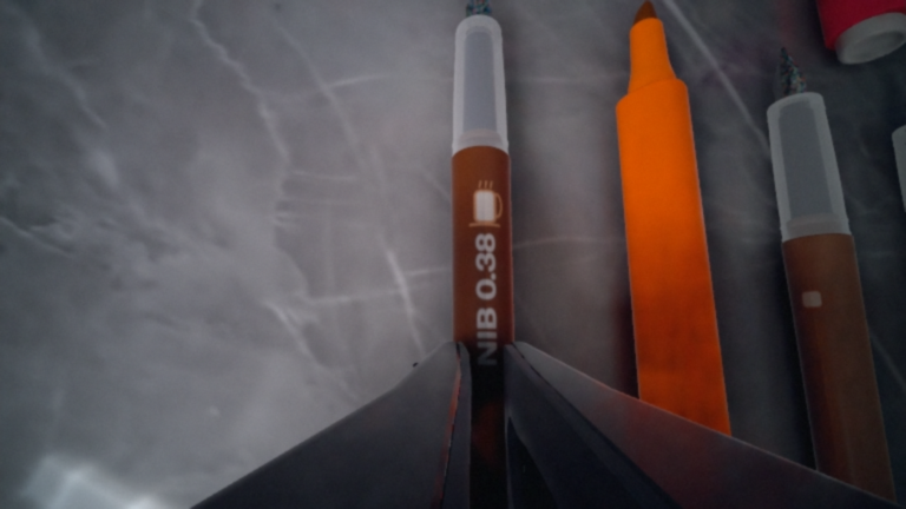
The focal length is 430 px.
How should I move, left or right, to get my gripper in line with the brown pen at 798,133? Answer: Hmm, right.
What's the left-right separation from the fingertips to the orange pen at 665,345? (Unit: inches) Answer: That's 1.4 in to the right.
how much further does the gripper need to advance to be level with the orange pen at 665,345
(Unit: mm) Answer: Estimated 7 mm.
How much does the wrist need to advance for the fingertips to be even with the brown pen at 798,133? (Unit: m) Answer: Roughly 0.033 m ahead of the tips.
